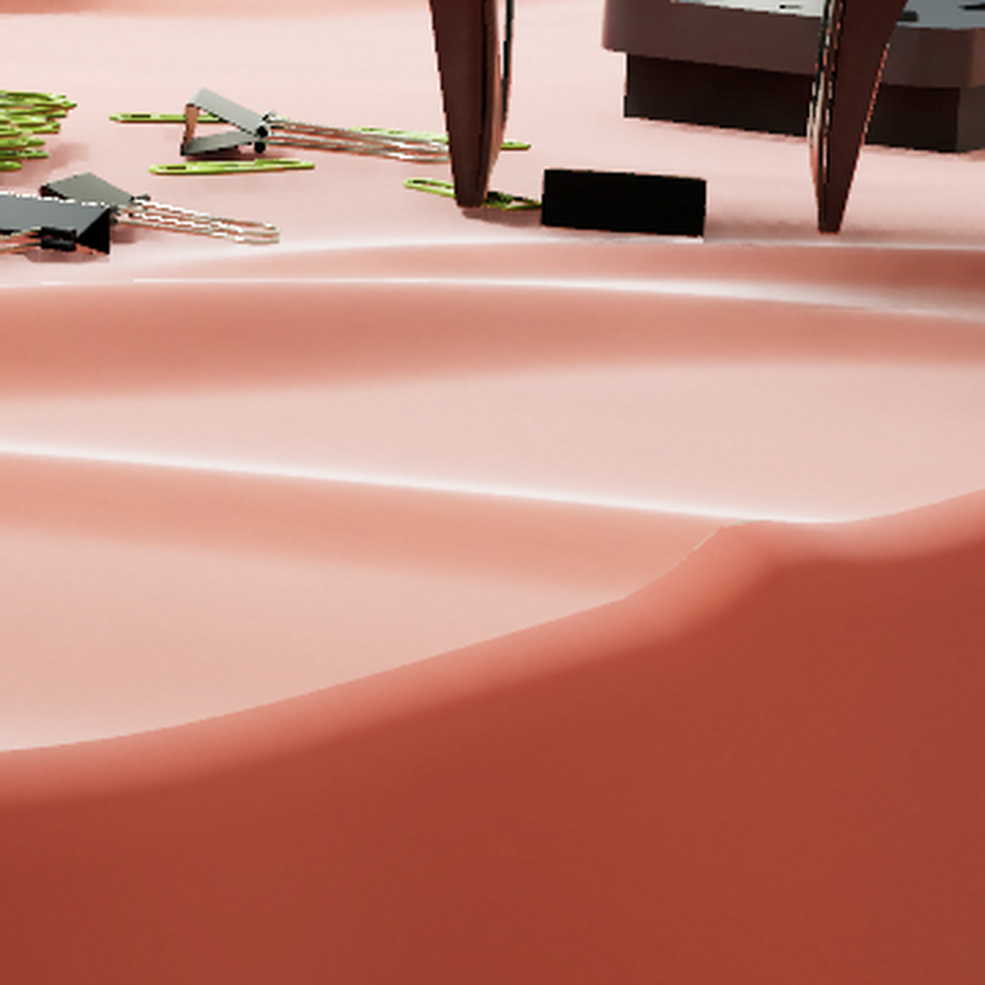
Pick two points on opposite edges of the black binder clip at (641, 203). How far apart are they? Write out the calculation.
Physical size: about 2.5 cm
Edge pixels: (541, 197), (705, 207)
Size in pixels = sqrt((705 - 541)^2 + (207 - 197)^2) = 164 px
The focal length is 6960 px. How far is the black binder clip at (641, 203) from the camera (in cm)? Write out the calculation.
Distance from the camera = focal length * physical size / size in pixels = 6960 * 2.5 / 164 = 106.1 cm
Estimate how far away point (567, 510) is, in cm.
77.2
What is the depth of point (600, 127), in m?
1.191
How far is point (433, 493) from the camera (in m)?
0.777
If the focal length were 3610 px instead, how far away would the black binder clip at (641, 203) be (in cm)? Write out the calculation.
Distance from the camera = focal length * physical size / size in pixels = 3610 * 2.5 / 164 = 55.0 cm
